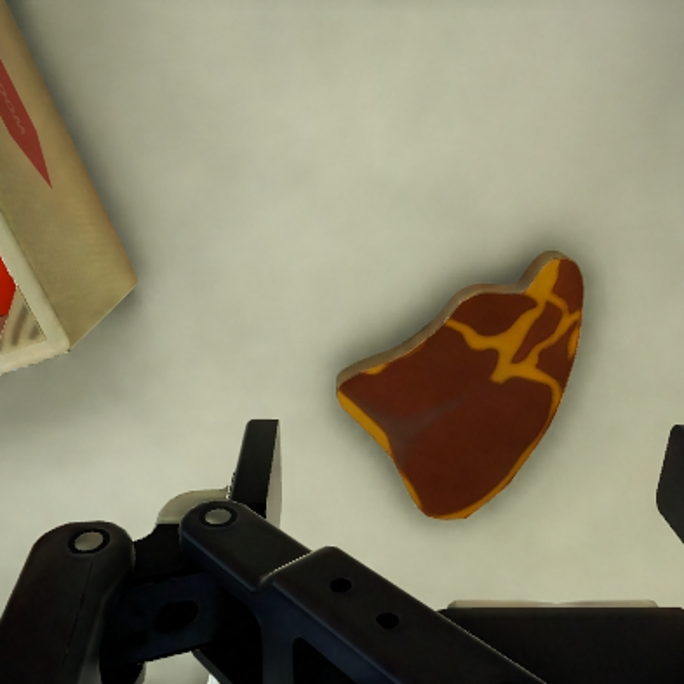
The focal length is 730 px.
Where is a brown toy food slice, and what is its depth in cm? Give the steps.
Position in the image: (474, 397)
Edge pixels: (389, 455), (582, 310)
Apparent size = sqrt((582 - 389)^2 + (455 - 310)^2) = 241 px
Actual size ≈ 7.4 cm
Distance = focal length * actual size / apparent size = 730 * 7.4 / 241 = 22.4 cm
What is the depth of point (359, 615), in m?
0.087
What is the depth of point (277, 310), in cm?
22.6
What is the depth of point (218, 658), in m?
0.117
